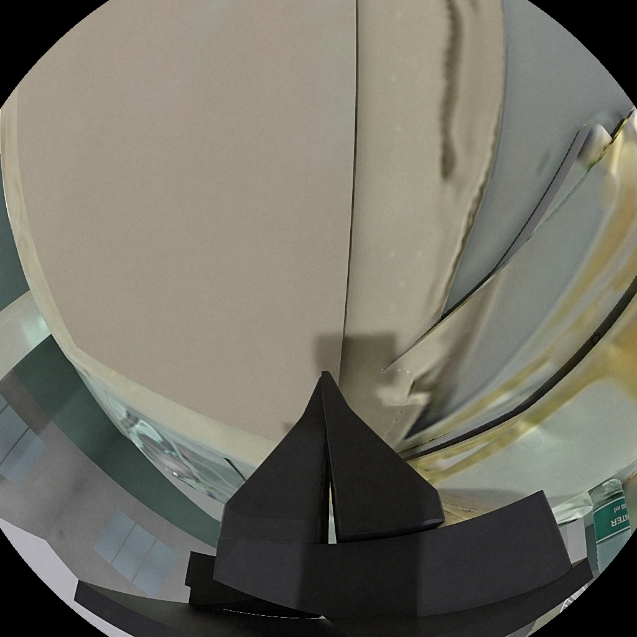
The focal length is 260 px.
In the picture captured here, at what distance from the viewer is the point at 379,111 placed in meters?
0.081

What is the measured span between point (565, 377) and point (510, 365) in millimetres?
37

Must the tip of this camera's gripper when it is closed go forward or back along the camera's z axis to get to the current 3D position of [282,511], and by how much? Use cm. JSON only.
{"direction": "back", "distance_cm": 7.4}

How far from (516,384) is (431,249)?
0.327 ft

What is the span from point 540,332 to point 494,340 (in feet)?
0.090

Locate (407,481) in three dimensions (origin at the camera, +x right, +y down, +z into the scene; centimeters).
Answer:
(1.7, 3.2, 4.3)

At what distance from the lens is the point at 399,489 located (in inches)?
1.61

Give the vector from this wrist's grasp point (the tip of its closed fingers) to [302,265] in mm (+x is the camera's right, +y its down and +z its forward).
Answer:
(-10, -52, -2)

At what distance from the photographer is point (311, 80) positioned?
2.66 inches

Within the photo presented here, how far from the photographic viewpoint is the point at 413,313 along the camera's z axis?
0.417 ft

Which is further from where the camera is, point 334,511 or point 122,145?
point 122,145

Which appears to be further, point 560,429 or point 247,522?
point 560,429

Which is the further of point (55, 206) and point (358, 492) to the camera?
point (55, 206)

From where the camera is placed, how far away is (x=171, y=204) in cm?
11.3

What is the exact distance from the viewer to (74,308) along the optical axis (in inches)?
8.77

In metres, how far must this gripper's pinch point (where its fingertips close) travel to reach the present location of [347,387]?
0.050

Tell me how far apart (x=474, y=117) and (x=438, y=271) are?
0.240 feet

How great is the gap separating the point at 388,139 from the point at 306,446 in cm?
11.2

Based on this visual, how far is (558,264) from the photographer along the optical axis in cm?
8.2

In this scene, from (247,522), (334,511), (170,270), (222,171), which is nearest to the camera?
(247,522)

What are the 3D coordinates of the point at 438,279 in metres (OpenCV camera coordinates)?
(0.056, -0.018, 0.114)

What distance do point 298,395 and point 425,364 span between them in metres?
0.080

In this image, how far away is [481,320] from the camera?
0.361 feet

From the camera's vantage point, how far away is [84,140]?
0.100 meters

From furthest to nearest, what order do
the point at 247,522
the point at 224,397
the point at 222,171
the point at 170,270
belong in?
the point at 224,397
the point at 170,270
the point at 222,171
the point at 247,522

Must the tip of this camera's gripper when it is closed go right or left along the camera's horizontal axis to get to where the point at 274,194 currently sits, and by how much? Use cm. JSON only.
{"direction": "left", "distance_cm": 2.1}

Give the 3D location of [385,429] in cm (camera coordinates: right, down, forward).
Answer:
(4.7, 7.8, 16.9)
